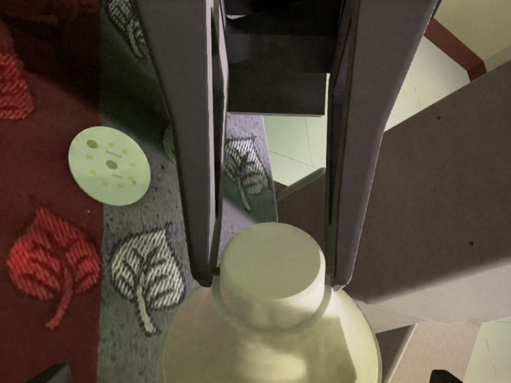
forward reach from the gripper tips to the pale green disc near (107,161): 21.3 cm.
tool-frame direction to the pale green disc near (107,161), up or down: Down.
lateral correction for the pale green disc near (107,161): Left.
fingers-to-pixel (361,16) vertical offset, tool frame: Up: 7.6 cm.
